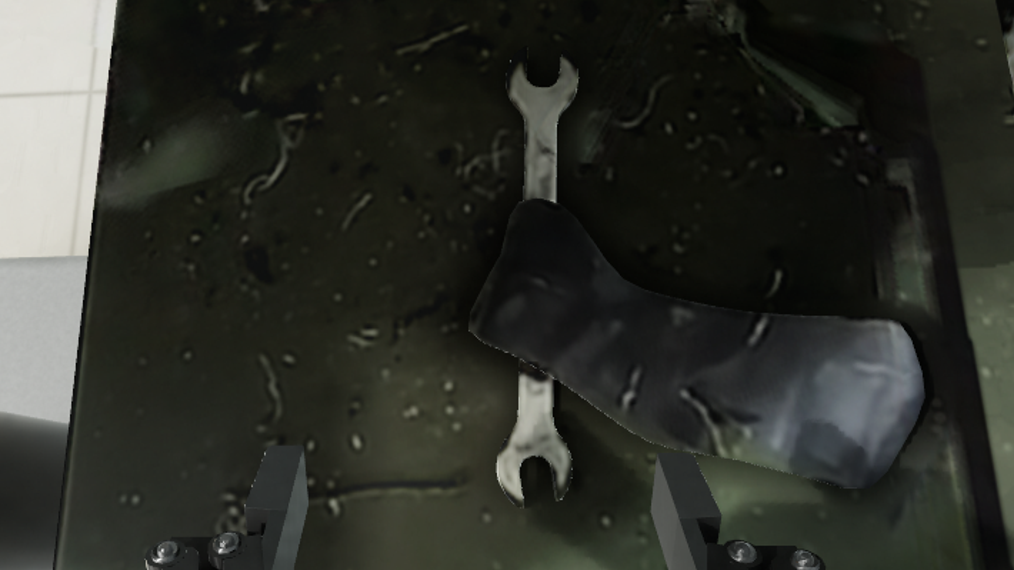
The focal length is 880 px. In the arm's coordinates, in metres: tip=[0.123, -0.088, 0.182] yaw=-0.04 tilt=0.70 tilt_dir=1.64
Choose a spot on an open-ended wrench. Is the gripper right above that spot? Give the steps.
Open-ended wrench: pixel (549, 103)
Going straight down, the gripper lands at: (491, 489)
Offset right in the image ≈ 0.017 m
Offset up in the image ≈ 0.126 m
Image right, in the arm's axes = (cos(yaw), sin(yaw)) = (cos(-0.04), sin(-0.04)) = (0.999, -0.040)
Image up, in the arm's axes = (-sin(yaw), cos(yaw)) = (0.040, 0.999)
Move = offset right · image right + offset up · image up = 0.017 · (0.999, -0.040) + 0.126 · (0.040, 0.999) = (0.022, 0.125) m
Goal = tip + move = (0.123, -0.088) + (0.022, 0.125) = (0.145, 0.037) m
Distance to move = √(0.022² + 0.125²) = 0.127 m
Lined up (within 0.02 m)? 0.127 ≥ 0.02, so no
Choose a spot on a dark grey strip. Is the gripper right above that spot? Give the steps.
Dark grey strip: pixel (757, 366)
Going straight down, the gripper lands at: (491, 489)
Offset right in the image ≈ 0.080 m
Offset up in the image ≈ 0.039 m
Image right, in the arm's axes = (cos(yaw), sin(yaw)) = (cos(-0.04), sin(-0.04)) = (0.999, -0.040)
Image up, in the arm's axes = (-sin(yaw), cos(yaw)) = (0.040, 0.999)
Move = offset right · image right + offset up · image up = 0.080 · (0.999, -0.040) + 0.039 · (0.040, 0.999) = (0.081, 0.036) m
Goal = tip + move = (0.123, -0.088) + (0.081, 0.036) = (0.204, -0.052) m
Distance to move = √(0.081² + 0.036²) = 0.089 m
Lined up (within 0.02 m)? 0.089 ≥ 0.02, so no
